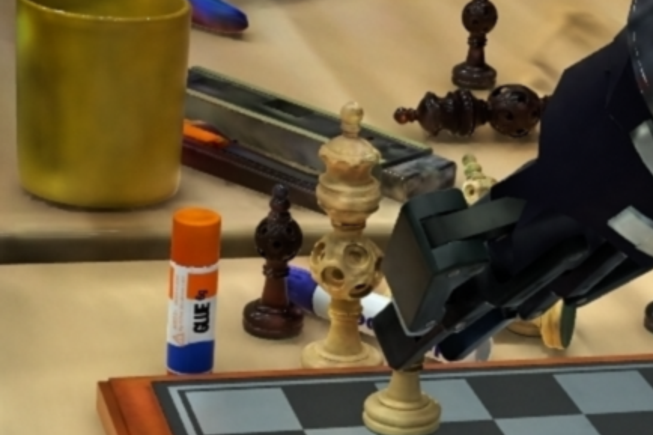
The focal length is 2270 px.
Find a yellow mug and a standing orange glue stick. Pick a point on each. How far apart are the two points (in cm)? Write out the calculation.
Yellow mug: at (92, 100), depth ≈ 112.1 cm
Standing orange glue stick: at (194, 352), depth ≈ 95.1 cm
Difference across the image ≈ 14.6 cm
Depth difference = 112.1 - 95.1 = 17.0 cm
Straight-line distance = √(difference across the image² + depth difference²) = √(14.6² + 17.0²) = 22.4 cm
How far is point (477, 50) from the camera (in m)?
1.41
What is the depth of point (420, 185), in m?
1.21
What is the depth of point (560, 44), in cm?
152.9
